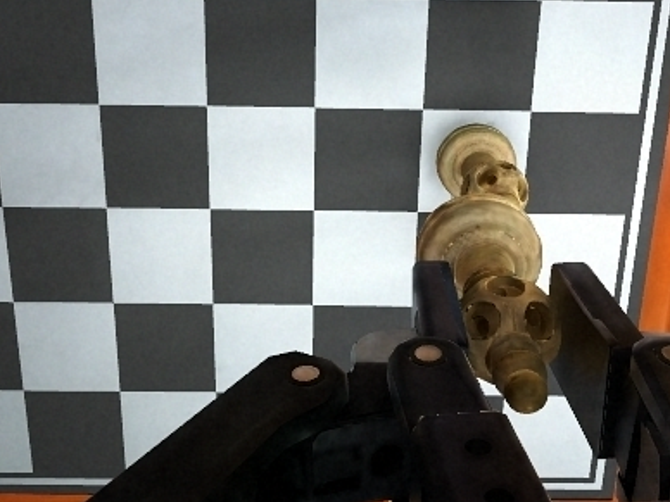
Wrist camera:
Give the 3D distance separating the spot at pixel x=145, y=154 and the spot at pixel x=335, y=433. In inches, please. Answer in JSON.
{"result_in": 8.4}

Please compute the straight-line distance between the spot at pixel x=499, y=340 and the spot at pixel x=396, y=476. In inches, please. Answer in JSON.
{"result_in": 1.5}

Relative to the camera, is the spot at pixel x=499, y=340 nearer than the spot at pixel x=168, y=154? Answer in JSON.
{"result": true}

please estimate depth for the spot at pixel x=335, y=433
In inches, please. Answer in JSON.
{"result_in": 4.6}

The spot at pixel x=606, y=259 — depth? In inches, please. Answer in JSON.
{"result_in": 12.8}

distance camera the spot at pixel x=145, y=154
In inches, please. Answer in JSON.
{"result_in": 12.2}

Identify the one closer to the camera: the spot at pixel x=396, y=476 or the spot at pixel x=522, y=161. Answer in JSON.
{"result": "spot at pixel x=396, y=476"}

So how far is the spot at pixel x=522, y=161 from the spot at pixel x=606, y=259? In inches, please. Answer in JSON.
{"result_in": 2.1}

